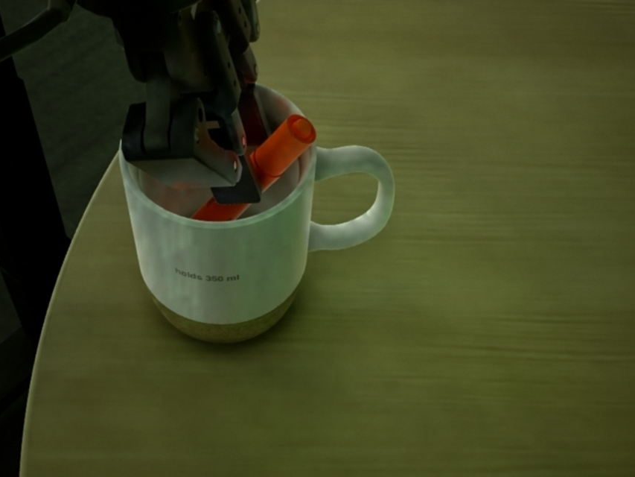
Query: In three-dimensional space, how far apart are the surface at <533, 430> and the surface at <315, 453>?
A: 0.067 m B: 0.183 m C: 0.111 m D: 0.041 m
Result: C
Query: Tell me the distance between the camera and the surface at <77, 32>.
A: 0.970 m B: 1.674 m C: 4.983 m D: 2.888 m
Result: B
Query: Measure the surface at <128, 350> to the surface at <543, 476>, straight line.
A: 0.218 m B: 0.134 m
Result: A
Query: I'm wondering how far the surface at <264, 117> is from the surface at <77, 32>.
A: 0.133 m B: 1.326 m C: 0.287 m D: 0.617 m
Result: B
Query: Quick one: depth of the surface at <543, 476>?
A: 0.171 m B: 0.281 m C: 0.764 m D: 0.463 m
Result: D
Query: At what distance from the camera does the surface at <264, 117> appear?
A: 1.908 m B: 0.446 m C: 1.175 m D: 0.724 m
Result: B
